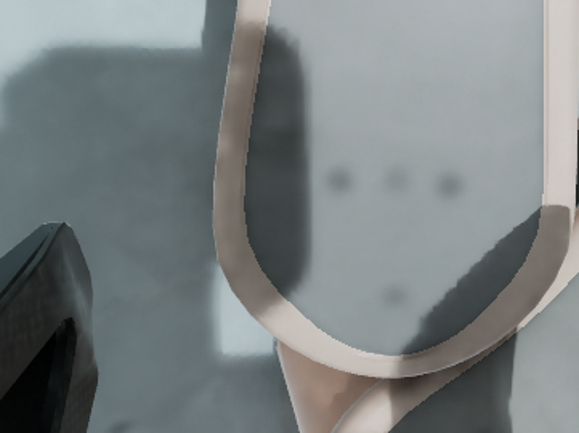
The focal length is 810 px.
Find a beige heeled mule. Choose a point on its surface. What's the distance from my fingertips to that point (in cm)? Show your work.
Where the fingertips would meet: at (341, 263), depth: about 10.6 cm
Beige heeled mule: at (457, 37), depth: about 11.7 cm
Forward = object depth - fingertip depth = 11.7 - 10.6 = 1.1 cm
Right of the fingertips: about 1.6 cm
Down from the fingertips: about -3.1 cm
Distance = sqrt(forward^2 + right^2 + down^2) = sqrt(1.1^2 + 1.6^2 + (-3.1)^2) = 3.7 cm
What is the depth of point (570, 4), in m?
0.116
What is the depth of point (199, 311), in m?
0.191
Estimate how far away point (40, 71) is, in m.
0.168
